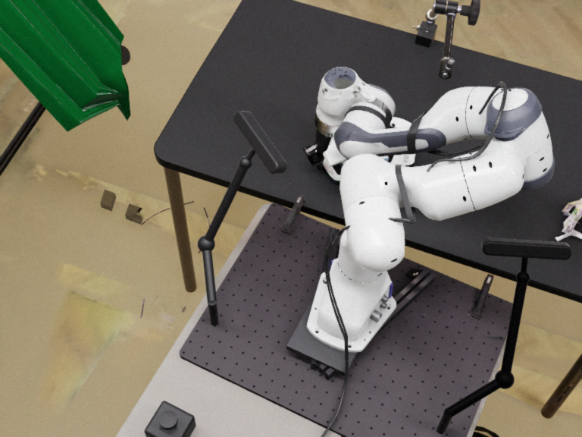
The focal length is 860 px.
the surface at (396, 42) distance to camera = 2.50 meters
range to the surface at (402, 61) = 2.46 meters
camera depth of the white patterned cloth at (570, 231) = 2.14 meters
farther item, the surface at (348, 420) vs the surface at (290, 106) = the surface at (290, 106)
